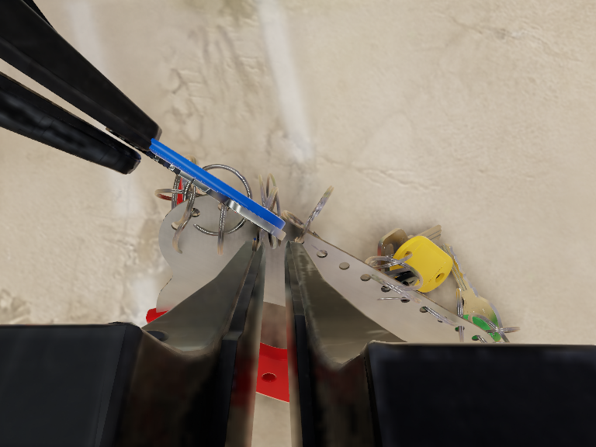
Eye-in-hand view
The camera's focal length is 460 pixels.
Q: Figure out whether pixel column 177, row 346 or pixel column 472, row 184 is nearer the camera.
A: Pixel column 177, row 346.
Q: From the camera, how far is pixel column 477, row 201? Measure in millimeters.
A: ~235 mm.
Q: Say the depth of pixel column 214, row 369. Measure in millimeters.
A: ~70 mm.
